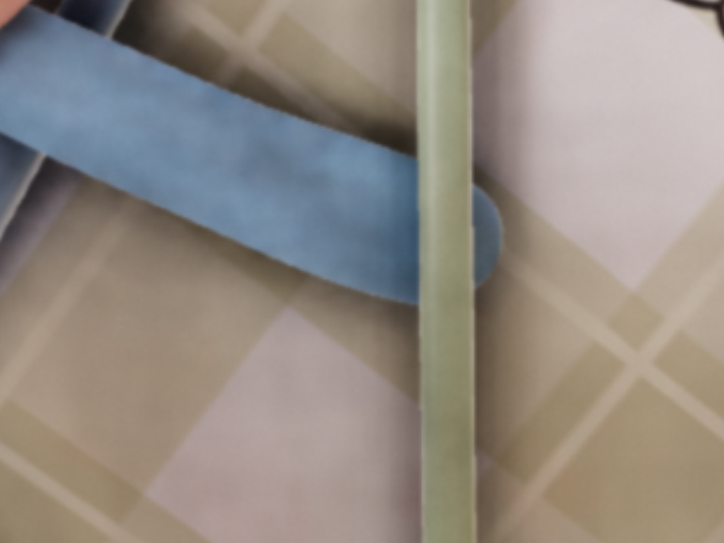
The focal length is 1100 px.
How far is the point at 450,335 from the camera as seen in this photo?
0.432 feet

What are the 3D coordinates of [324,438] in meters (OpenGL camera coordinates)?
(-0.005, -0.023, -0.151)

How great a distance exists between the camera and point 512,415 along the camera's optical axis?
148 millimetres

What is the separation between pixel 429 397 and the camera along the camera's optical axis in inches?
5.27

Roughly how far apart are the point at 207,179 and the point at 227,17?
0.03m

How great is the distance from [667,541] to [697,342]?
0.03m

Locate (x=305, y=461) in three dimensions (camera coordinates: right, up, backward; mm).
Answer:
(-8, -26, -152)

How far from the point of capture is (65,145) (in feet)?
0.43

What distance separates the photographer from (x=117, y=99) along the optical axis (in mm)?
129

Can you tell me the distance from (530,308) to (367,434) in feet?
0.09

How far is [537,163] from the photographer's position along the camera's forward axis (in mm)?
143

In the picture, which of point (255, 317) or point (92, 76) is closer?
point (92, 76)

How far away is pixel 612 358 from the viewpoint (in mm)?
145

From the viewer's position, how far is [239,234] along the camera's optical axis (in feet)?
0.44
